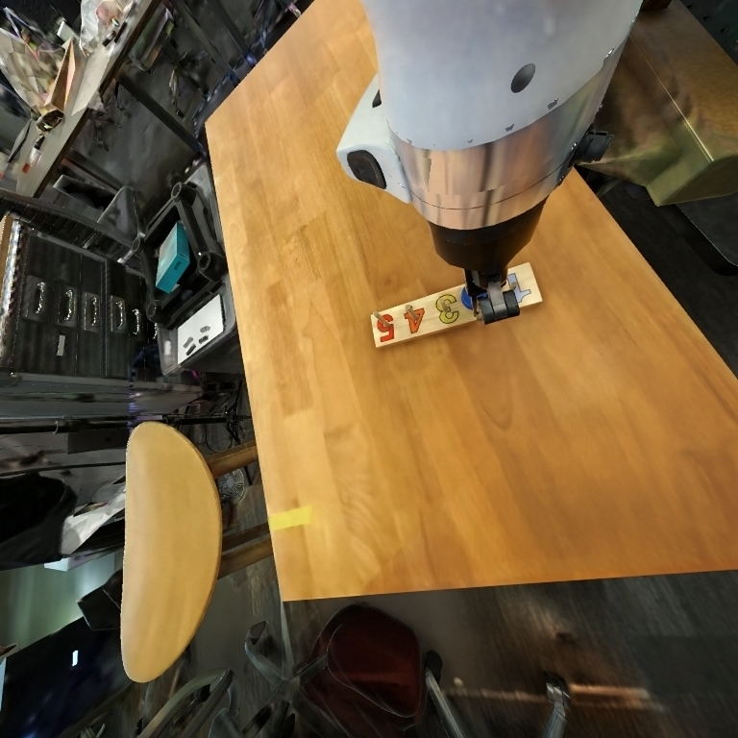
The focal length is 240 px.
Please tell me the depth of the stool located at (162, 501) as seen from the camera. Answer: about 18.4 inches
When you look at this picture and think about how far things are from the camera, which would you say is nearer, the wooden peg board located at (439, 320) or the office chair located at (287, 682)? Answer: the wooden peg board
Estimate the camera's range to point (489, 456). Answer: about 11.3 inches
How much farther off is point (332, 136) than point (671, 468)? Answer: about 9.9 inches
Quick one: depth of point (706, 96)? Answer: about 3.9 inches
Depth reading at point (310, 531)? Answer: about 14.6 inches
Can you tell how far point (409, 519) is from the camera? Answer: about 12.4 inches
